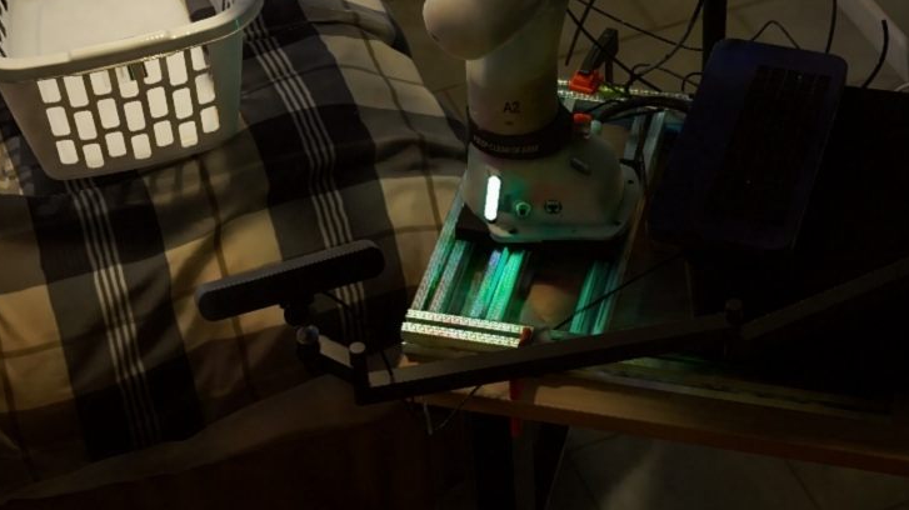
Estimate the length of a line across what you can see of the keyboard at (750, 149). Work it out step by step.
Physical size ≈ 17.4 cm
Endpoints: (681, 127), (817, 171)
Size in the image = sqrt((817 - 681)^2 + (171 - 127)^2) = 143 px
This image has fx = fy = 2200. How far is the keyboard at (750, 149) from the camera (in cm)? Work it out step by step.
Distance = focal length * physical size / size in the image = 2200 * 17.4 / 143 = 267.7 cm
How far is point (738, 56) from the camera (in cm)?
274.1
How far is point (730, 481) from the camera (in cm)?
341.3
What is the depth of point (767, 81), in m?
2.700
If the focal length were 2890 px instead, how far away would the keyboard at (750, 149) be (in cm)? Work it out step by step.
Distance = focal length * physical size / size in the image = 2890 * 17.4 / 143 = 351.7 cm
